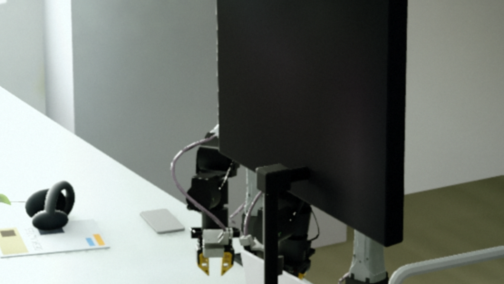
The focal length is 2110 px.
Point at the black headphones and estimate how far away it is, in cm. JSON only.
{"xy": [45, 211], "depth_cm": 501.6}
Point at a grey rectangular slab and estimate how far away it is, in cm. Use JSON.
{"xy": [159, 222], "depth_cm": 505.9}
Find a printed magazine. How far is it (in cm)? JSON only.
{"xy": [69, 236], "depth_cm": 498.9}
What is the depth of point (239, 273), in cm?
477.5
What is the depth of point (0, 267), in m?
4.83
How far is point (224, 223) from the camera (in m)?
4.41
